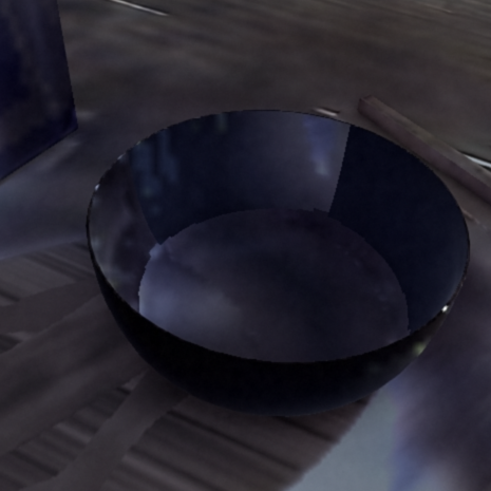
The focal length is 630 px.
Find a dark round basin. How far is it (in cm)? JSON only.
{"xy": [218, 246], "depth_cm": 47.5}
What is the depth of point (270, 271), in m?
0.462
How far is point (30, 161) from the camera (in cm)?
52.2
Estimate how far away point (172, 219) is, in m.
0.467
